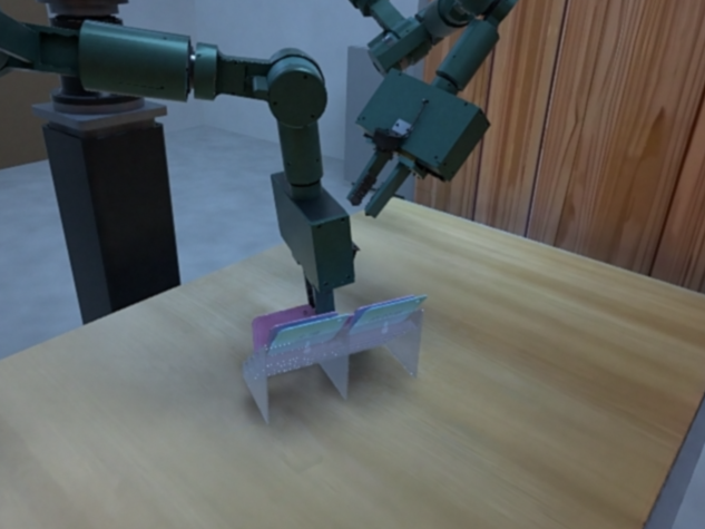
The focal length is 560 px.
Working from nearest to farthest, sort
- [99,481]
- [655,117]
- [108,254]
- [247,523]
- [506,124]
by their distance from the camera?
[247,523]
[99,481]
[108,254]
[655,117]
[506,124]

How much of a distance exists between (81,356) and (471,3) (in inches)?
26.42

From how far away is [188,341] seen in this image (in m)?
0.774

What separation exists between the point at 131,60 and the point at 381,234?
0.698m

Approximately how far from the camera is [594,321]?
85.9cm

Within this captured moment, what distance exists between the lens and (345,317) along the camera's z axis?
1.953 feet

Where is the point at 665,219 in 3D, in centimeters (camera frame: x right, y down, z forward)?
(56.4, -8.0, 101.3)

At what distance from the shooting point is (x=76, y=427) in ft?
2.044

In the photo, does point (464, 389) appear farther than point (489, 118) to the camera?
No

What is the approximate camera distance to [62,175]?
876 mm

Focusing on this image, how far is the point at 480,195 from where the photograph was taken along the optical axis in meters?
1.250

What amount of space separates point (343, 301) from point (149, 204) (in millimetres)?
359

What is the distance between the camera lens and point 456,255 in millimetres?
1044

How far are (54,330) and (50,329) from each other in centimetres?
1.7

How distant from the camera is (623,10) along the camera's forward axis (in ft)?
3.087

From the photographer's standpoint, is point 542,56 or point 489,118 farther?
point 489,118

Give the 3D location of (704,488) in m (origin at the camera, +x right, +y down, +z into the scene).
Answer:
(0.942, 0.599, 1.524)
